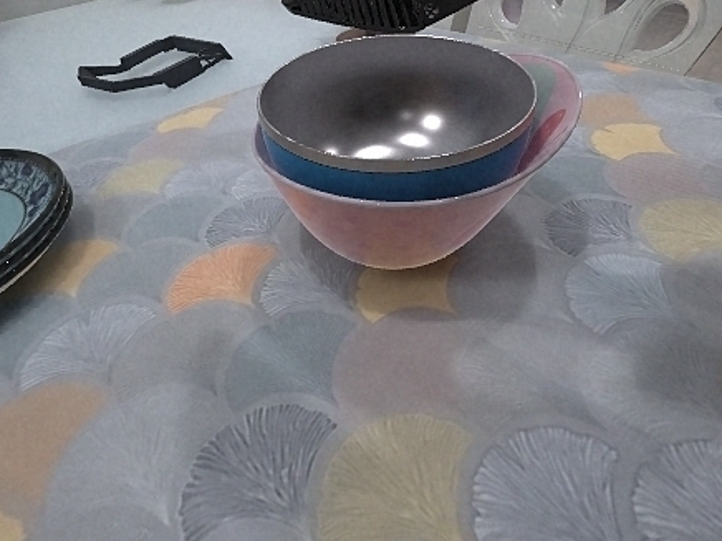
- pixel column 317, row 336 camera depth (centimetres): 20.4
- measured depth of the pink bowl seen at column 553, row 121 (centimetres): 19.4
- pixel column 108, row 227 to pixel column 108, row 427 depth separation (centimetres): 10.0
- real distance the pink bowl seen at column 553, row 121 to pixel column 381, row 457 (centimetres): 15.2
